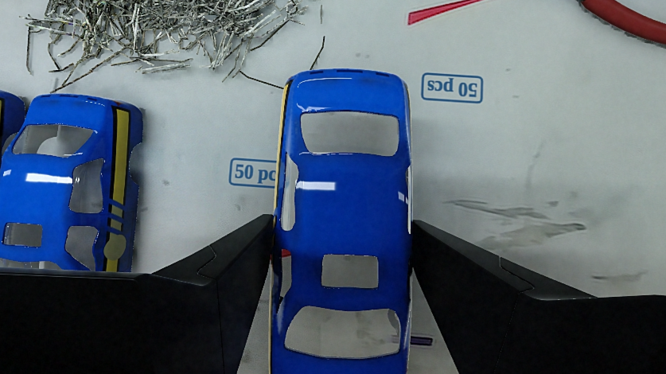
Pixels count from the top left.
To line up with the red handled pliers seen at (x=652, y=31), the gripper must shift right.
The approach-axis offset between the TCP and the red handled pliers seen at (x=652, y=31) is 71 millimetres.
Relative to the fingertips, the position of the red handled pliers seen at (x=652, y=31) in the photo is higher.
